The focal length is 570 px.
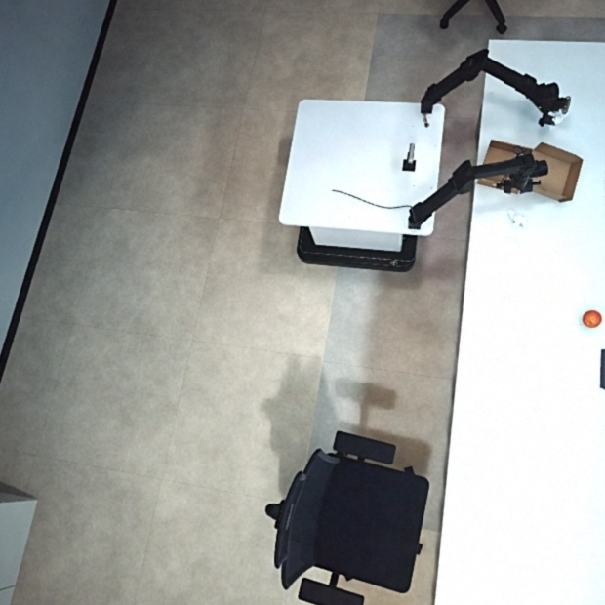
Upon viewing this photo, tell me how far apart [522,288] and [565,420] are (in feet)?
1.851

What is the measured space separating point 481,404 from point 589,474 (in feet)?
1.535

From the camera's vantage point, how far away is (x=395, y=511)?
249.0 centimetres

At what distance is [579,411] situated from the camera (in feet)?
7.391

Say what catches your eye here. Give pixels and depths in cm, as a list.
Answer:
- chair (322,523): 252.5 cm

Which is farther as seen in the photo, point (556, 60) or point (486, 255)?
point (556, 60)

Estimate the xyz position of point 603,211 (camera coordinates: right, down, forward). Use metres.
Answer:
(1.310, -0.397, 2.462)

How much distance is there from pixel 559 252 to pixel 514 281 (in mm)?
233

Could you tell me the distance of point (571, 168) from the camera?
2512 mm

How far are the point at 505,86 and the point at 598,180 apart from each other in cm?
63.0

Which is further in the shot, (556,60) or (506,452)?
(556,60)

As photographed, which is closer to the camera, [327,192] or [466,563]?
[466,563]

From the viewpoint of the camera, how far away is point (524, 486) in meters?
2.209

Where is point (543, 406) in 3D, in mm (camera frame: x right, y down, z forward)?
(967, 417, 2279)

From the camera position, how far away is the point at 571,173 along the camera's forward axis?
2499 mm

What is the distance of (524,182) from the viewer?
2.293 metres

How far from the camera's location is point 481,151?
103.62 inches

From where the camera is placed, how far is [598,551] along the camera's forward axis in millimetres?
2107
